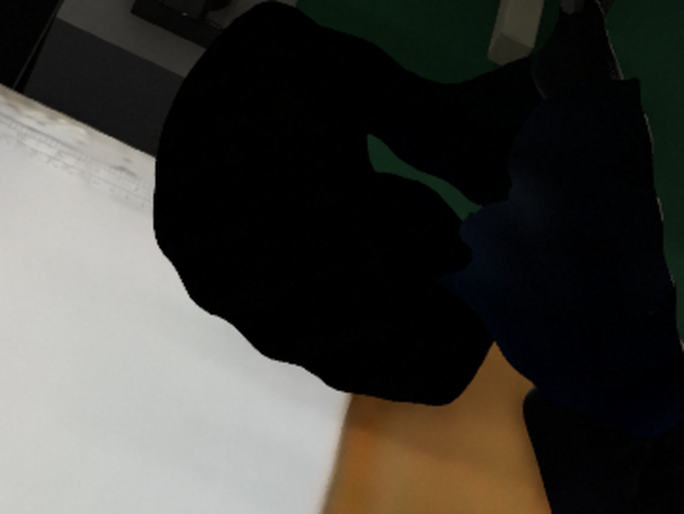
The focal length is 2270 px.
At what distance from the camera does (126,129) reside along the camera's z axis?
1.502m

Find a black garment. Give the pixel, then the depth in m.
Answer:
(360, 321), 1.244 m

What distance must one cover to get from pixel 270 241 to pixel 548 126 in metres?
0.238

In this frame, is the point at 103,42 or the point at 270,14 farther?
the point at 103,42

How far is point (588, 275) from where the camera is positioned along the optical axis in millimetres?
1085

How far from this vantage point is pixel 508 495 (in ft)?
4.273

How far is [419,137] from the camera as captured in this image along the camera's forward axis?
1165mm

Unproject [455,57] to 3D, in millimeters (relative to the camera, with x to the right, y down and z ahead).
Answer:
(147, -258, 2937)

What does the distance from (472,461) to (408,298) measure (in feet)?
0.442

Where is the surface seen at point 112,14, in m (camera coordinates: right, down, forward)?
(-0.149, -0.158, 1.482)

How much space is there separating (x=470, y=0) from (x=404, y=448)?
1808 millimetres

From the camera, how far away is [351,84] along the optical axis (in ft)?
3.776

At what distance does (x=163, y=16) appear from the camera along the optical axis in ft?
4.877

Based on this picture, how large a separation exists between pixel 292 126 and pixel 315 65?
1.57 inches

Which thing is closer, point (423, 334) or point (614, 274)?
point (614, 274)

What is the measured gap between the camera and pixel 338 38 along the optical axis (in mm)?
1136

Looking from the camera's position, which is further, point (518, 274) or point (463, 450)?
point (463, 450)

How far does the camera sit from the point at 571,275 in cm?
108.7
